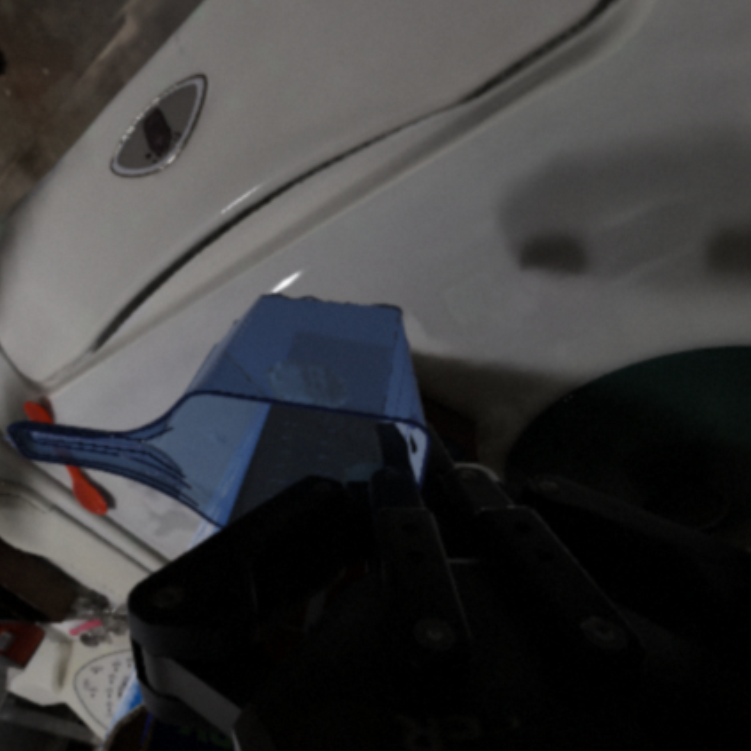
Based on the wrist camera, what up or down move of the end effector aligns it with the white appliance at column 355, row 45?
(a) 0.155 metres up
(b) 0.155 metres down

(a)

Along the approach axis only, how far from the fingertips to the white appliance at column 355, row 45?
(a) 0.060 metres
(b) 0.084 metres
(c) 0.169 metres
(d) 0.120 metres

(c)

